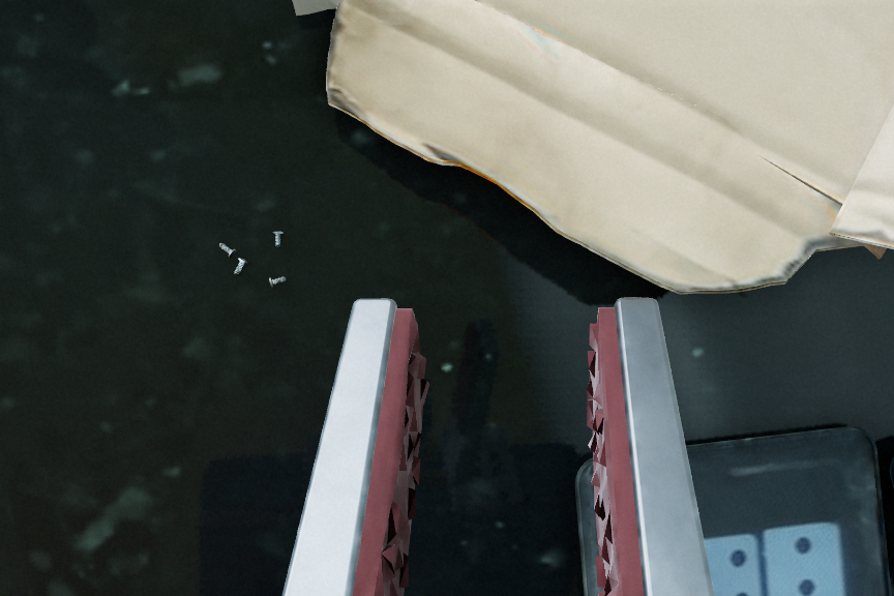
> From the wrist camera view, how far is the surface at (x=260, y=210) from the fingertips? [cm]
Distance is 9.9 cm.
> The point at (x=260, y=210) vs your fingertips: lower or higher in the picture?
In the picture, the point at (x=260, y=210) appears higher than the fingertips.
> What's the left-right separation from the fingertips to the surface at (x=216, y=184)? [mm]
It comes to 66 mm to the left.
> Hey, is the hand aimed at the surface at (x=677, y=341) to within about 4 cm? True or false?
False
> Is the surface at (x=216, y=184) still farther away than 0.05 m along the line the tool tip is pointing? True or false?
True
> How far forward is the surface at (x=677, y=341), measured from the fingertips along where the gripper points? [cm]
Looks like 6.0 cm.
